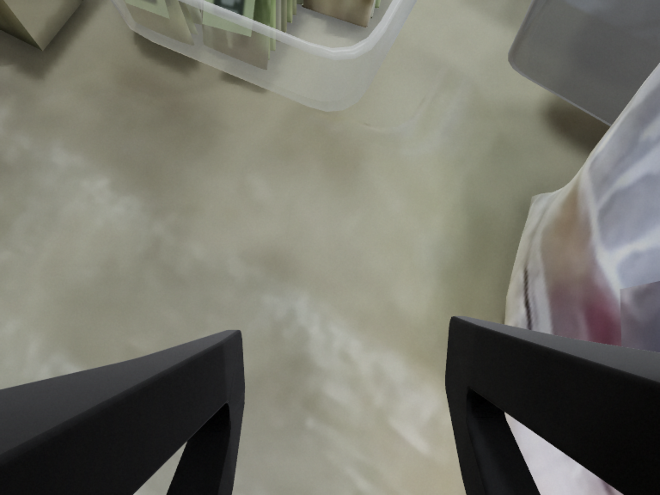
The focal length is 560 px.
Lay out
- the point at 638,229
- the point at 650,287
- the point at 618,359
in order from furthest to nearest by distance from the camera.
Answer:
the point at 638,229 > the point at 650,287 > the point at 618,359

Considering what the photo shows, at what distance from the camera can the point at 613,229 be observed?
0.167 meters

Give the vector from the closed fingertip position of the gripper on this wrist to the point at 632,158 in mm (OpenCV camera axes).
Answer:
(84, -45, 59)

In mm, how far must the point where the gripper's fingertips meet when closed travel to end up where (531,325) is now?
124

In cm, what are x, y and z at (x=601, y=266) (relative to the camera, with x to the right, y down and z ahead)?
(8.4, 0.6, 17.4)

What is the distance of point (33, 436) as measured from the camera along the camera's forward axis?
36mm

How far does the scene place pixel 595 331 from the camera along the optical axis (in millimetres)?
177

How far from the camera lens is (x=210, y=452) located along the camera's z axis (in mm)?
85

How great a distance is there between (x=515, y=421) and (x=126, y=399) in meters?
0.182

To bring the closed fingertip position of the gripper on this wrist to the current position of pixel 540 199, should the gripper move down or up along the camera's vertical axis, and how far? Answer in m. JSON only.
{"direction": "up", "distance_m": 0.041}

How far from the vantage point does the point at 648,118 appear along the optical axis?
15.2 centimetres

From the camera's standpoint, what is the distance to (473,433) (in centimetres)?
8.4

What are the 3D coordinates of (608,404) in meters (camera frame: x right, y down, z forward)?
(0.023, 0.013, 0.046)

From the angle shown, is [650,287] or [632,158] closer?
[650,287]

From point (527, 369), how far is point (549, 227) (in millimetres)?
167

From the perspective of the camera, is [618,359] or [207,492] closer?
[618,359]

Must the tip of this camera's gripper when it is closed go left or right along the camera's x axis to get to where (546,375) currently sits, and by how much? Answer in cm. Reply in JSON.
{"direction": "right", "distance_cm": 2.0}

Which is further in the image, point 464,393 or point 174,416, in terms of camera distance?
point 464,393

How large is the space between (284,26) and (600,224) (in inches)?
7.77

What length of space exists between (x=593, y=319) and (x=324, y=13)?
0.702 ft

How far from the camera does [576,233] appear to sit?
0.192m

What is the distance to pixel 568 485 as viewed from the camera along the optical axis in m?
0.180

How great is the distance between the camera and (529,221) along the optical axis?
247 mm

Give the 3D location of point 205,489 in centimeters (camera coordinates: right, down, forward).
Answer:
(-1.8, 3.5, 8.0)

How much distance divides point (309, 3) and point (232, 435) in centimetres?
26.8

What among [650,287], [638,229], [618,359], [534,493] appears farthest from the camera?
[638,229]

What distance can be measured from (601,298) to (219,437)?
0.136m
